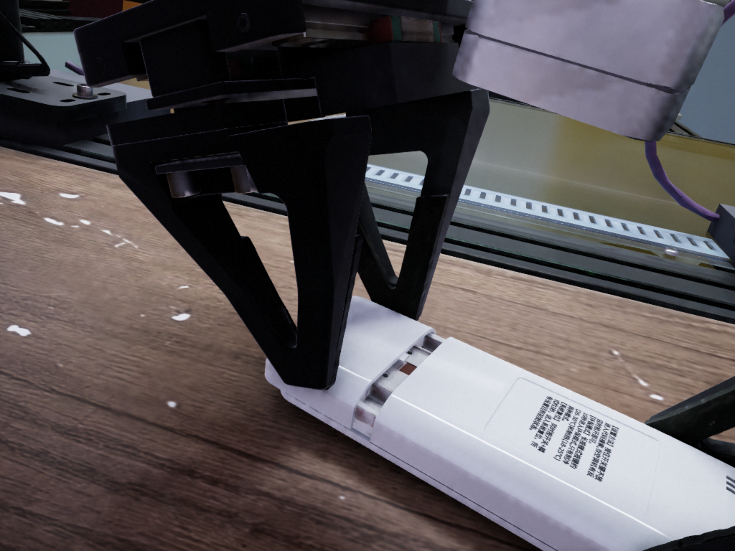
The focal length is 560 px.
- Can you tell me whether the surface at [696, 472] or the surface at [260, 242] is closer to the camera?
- The surface at [696, 472]
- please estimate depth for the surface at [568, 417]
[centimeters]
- Approximately 16.0 centimeters
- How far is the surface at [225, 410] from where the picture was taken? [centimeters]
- Approximately 16.9 centimeters
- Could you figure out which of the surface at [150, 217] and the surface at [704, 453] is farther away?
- The surface at [150, 217]
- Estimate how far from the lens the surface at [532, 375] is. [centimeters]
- Approximately 17.6 centimeters
